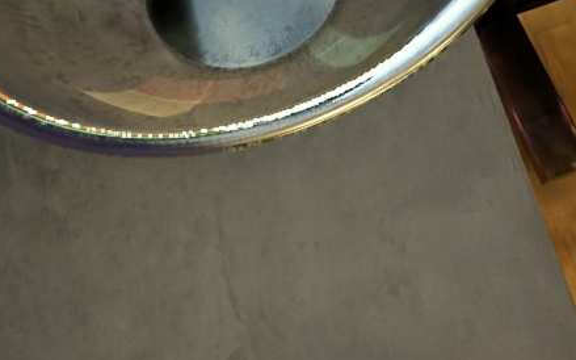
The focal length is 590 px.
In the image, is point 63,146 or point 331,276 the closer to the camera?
point 63,146

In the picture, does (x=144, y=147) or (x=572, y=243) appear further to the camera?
(x=572, y=243)

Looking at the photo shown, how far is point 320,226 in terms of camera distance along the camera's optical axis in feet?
0.770

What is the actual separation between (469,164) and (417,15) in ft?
0.231

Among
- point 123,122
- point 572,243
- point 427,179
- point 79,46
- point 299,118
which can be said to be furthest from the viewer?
point 572,243

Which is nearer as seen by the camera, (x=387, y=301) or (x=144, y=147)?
(x=144, y=147)

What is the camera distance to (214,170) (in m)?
0.247

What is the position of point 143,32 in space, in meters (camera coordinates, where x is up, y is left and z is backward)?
(0.059, 0.057, -0.229)

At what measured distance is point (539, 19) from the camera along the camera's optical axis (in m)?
1.053

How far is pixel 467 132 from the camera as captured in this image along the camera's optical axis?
237 millimetres

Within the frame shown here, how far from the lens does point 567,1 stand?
1055mm

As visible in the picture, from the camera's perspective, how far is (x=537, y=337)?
21.5 cm

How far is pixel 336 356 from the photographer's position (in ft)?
0.725

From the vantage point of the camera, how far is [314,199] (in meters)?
0.238

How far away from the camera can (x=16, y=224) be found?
0.825ft

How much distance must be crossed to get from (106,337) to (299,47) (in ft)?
0.446

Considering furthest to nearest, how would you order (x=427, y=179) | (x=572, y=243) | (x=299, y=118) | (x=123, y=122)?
(x=572, y=243) > (x=427, y=179) > (x=123, y=122) > (x=299, y=118)

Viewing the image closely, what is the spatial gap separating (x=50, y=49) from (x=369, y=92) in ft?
0.424

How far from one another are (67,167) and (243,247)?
0.088m

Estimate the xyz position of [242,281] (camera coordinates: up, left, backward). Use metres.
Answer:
(-0.040, 0.018, -0.233)

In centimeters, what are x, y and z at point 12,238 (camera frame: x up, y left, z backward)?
(-2.5, 11.9, -25.0)

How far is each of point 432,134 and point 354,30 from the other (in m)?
0.056

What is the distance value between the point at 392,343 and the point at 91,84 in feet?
0.469
